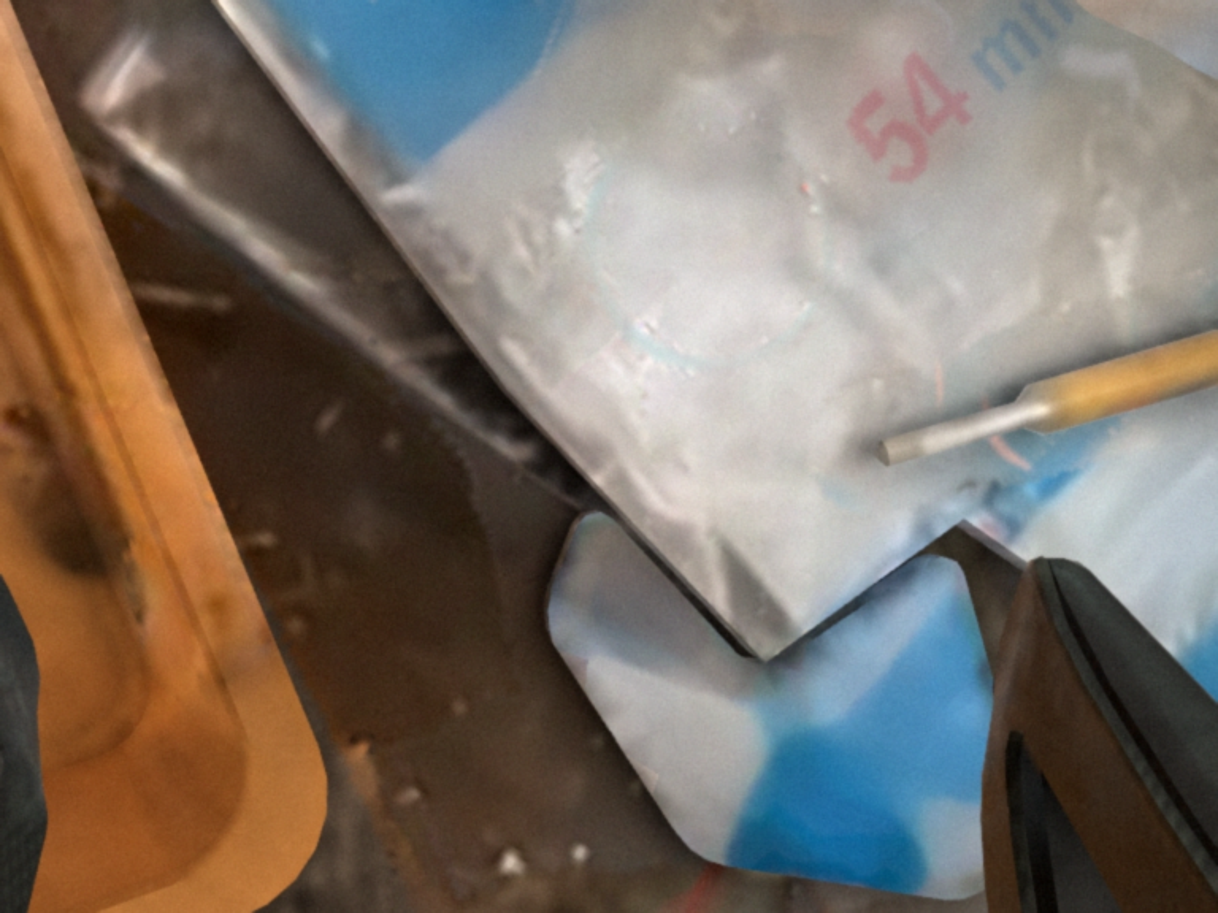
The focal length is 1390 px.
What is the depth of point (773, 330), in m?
0.29
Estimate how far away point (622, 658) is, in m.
0.28
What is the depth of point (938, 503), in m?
0.29
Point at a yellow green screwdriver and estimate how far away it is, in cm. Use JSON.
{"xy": [1068, 400], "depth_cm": 28.1}
